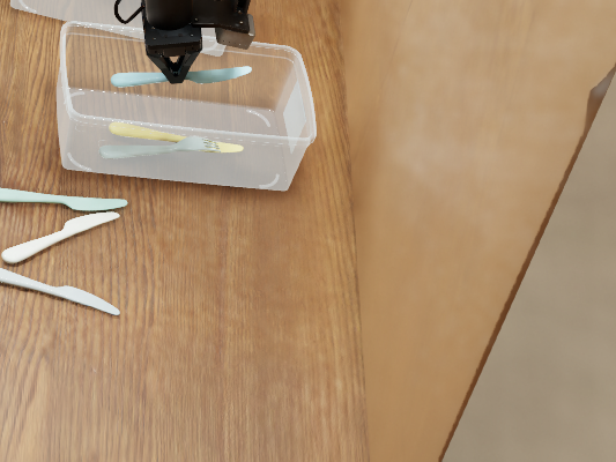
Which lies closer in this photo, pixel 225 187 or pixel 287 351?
pixel 287 351

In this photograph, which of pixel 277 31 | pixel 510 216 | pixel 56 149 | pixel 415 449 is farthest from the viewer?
pixel 277 31

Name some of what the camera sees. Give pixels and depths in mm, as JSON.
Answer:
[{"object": "mint green plastic knife", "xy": [26, 198], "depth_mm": 2731}, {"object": "white plastic knife", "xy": [73, 229], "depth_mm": 2715}]

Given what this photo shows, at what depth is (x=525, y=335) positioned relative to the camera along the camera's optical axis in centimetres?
392.8

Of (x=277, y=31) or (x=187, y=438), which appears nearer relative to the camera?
(x=187, y=438)

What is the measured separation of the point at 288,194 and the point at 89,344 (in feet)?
1.293

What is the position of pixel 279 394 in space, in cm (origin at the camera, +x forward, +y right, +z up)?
(261.4, -3.3, -18.7)

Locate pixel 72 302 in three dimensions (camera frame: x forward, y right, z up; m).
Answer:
(2.637, -0.273, -0.082)

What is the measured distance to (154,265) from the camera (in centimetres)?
271.6

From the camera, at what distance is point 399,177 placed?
2663mm

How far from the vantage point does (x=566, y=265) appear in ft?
13.418

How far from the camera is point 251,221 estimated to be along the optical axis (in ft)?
9.236

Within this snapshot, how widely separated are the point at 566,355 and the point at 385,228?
1296 millimetres

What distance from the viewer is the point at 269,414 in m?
2.588

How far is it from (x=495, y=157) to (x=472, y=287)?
131 millimetres

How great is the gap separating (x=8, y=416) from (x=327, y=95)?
0.753 meters

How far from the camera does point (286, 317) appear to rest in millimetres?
2708

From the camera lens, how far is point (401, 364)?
2.505 m
